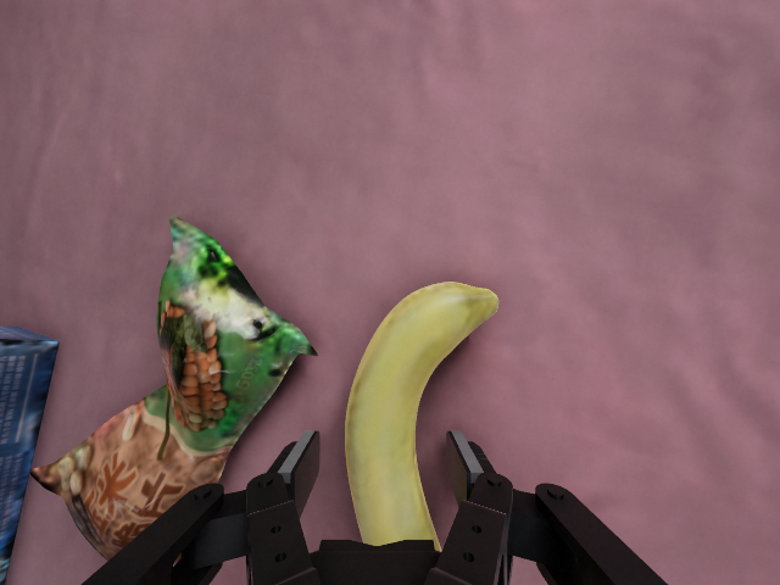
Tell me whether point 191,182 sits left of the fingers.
yep
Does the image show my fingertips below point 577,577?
nope
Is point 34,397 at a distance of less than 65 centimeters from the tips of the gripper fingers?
yep
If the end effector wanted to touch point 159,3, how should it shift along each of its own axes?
15.6 centimeters left / 28.0 centimeters up / 4.9 centimeters forward
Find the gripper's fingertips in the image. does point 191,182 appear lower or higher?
higher
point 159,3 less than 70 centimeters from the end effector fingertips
yep
